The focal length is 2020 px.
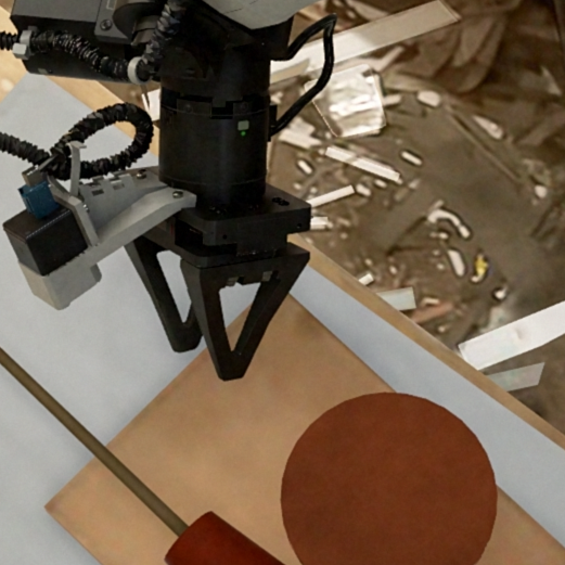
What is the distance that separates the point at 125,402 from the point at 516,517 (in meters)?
0.223

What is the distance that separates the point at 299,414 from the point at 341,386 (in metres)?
0.027

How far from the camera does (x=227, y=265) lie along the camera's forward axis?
40.56 inches

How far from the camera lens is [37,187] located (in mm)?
1003

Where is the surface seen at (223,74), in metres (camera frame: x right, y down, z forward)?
(-0.030, -0.105, 1.018)

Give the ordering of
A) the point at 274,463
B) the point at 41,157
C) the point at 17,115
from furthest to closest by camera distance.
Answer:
the point at 17,115, the point at 274,463, the point at 41,157

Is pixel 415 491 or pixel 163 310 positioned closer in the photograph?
pixel 415 491

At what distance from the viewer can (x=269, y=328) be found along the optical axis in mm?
1111

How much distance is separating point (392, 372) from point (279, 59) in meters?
0.191

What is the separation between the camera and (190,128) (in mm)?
1029

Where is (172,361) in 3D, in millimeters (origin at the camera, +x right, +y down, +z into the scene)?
(-61, 44, 1120)

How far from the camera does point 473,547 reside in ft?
3.311

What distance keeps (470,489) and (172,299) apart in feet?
0.655

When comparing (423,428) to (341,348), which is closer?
(423,428)

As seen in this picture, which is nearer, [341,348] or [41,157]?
[41,157]

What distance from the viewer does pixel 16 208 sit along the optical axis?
1151mm

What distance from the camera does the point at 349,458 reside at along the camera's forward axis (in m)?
1.026

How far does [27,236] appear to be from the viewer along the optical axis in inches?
39.37

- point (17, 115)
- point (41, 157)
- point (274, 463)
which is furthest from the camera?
point (17, 115)

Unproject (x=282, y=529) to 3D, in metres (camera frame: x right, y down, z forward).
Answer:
(0.000, 0.132, 1.076)

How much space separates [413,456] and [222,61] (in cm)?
22.2

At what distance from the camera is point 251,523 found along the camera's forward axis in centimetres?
107.8

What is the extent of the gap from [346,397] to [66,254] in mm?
183
